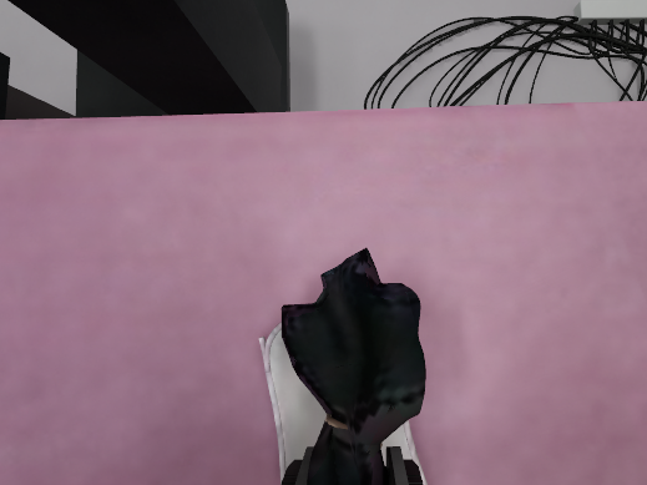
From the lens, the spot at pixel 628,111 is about 18.4cm away.
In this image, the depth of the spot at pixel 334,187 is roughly 20.9cm.
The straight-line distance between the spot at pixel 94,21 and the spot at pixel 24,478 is 35.7cm.
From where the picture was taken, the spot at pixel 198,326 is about 21.9cm away.
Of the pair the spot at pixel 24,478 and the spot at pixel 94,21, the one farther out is the spot at pixel 94,21.
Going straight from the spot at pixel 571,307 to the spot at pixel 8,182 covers 39.0cm.
